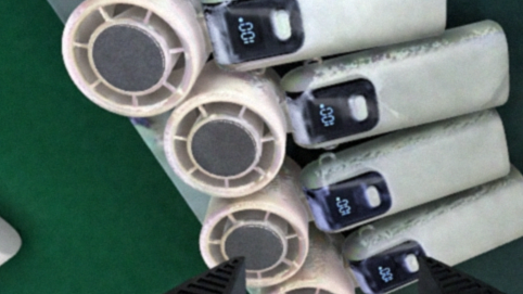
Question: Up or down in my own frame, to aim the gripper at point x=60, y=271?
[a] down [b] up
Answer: a

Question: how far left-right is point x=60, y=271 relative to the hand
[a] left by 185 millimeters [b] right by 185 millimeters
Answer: a

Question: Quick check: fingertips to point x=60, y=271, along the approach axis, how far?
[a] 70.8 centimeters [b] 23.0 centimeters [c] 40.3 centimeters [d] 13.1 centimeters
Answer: d

